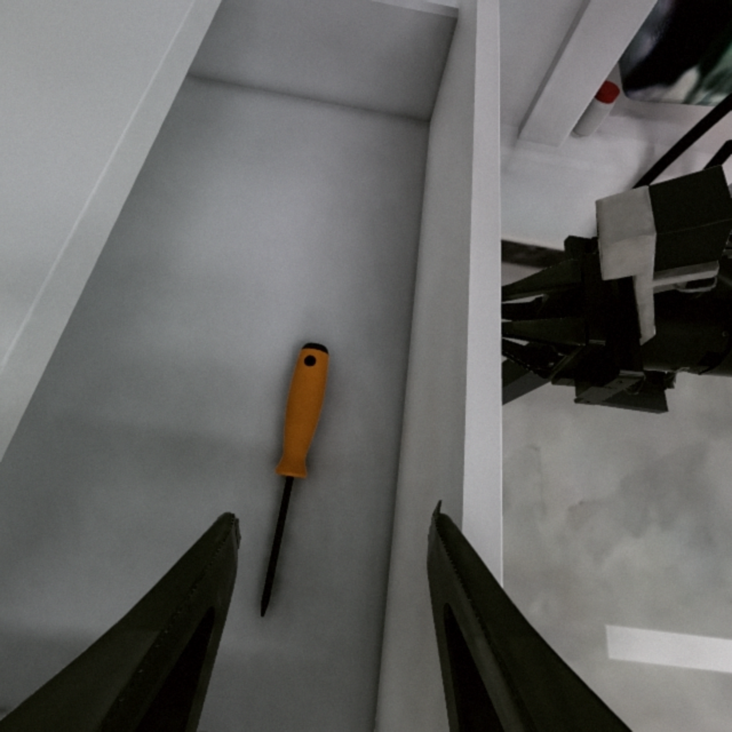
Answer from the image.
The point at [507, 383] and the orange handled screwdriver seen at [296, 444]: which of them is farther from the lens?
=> the point at [507, 383]
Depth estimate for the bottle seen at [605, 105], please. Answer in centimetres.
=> 67.8 centimetres
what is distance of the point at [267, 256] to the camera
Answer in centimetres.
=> 30.9 centimetres
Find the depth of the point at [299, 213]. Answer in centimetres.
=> 32.8 centimetres
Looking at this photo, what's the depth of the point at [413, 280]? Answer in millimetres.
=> 315 millimetres
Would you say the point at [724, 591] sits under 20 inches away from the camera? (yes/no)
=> no
